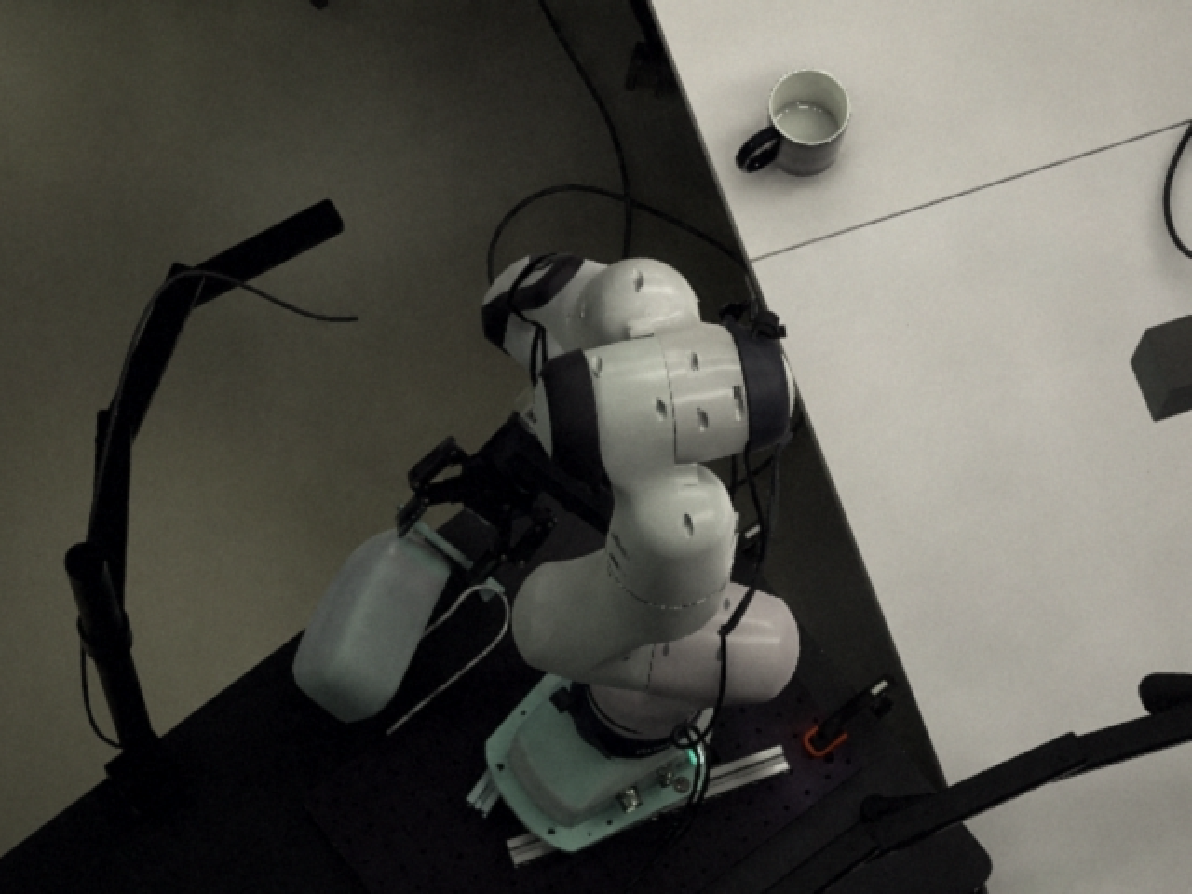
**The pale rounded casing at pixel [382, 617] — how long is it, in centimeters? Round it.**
approximately 20 centimeters

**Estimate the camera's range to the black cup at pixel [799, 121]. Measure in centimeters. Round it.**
approximately 471 centimeters

